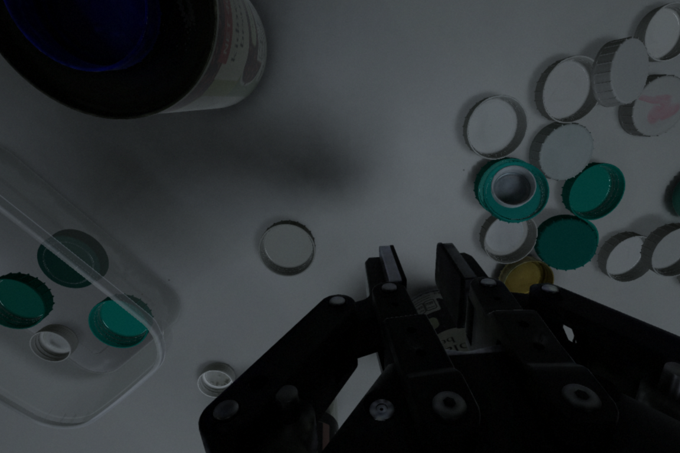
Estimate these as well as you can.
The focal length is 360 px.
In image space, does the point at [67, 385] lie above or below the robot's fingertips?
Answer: below
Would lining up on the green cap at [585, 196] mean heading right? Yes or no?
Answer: yes
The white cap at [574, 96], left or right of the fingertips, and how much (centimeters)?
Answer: 12.4 centimeters to the right
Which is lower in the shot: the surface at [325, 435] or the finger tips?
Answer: the surface at [325, 435]
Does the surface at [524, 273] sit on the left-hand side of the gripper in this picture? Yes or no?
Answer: no
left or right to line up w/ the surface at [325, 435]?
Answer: left
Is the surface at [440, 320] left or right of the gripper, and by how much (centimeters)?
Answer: 3.3 centimeters to the right
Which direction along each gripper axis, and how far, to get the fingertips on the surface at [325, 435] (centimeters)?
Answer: 4.8 centimeters to the left, 15.5 centimeters down, 4.0 centimeters forward
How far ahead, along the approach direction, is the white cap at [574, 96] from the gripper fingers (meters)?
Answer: 0.101 meters
